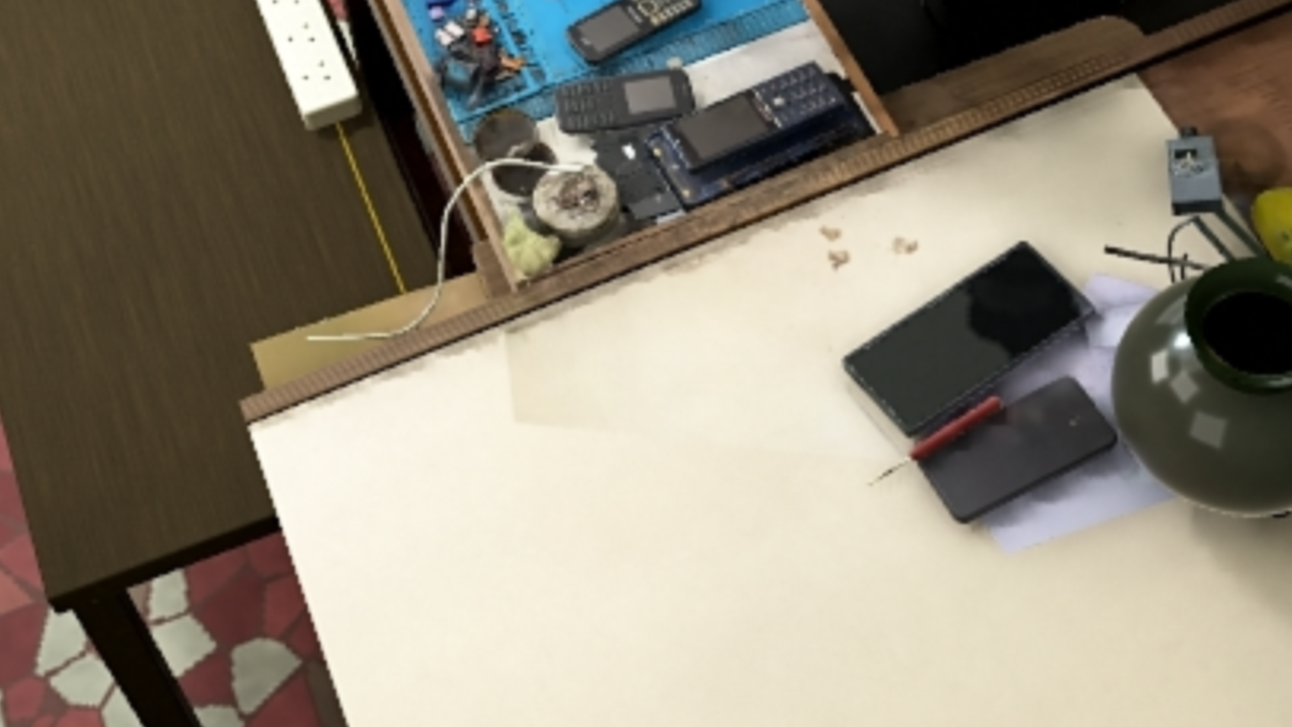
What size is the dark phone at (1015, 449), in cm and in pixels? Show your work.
Real size: about 13.0 cm
Edge pixels: (934, 491), (1098, 407)
Size in pixels = sqrt((1098 - 934)^2 + (491 - 407)^2) = 184 px
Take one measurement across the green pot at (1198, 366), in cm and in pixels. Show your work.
Real size: about 16.3 cm
Edge pixels: (1239, 257), (1239, 513)
Size in pixels = 513 - 257 = 256 px
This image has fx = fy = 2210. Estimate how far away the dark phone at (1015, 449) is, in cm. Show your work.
Depth = focal length * real size / size in pixels = 2210 * 13.0 / 184 = 156.1 cm
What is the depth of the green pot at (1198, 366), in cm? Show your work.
Depth = focal length * real size / size in pixels = 2210 * 16.3 / 256 = 140.7 cm
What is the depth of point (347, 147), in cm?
200.3
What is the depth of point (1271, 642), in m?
1.43
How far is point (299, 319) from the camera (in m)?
1.90
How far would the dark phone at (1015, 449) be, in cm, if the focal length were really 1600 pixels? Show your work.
Depth = focal length * real size / size in pixels = 1600 * 13.0 / 184 = 113.0 cm
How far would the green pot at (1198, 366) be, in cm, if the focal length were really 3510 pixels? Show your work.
Depth = focal length * real size / size in pixels = 3510 * 16.3 / 256 = 223.5 cm
